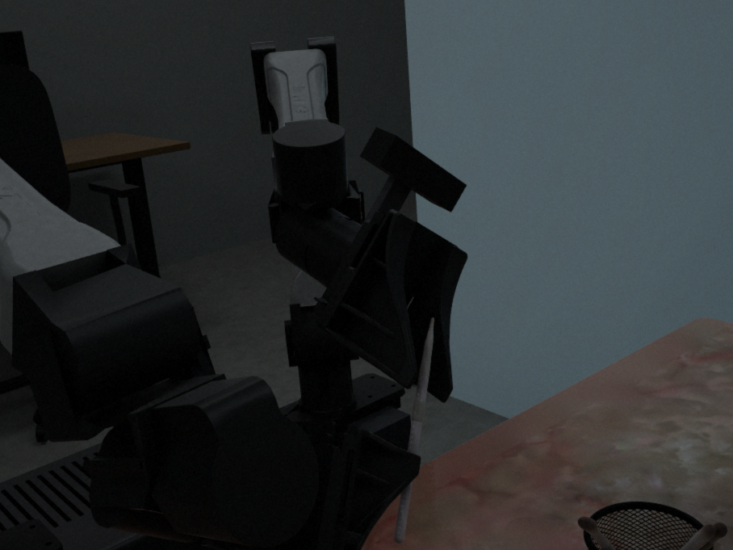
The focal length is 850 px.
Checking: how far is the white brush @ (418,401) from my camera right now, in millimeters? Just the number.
568
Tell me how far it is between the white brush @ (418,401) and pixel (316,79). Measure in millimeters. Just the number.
418
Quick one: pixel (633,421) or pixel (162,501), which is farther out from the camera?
pixel (633,421)
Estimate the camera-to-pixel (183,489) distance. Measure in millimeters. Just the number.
364
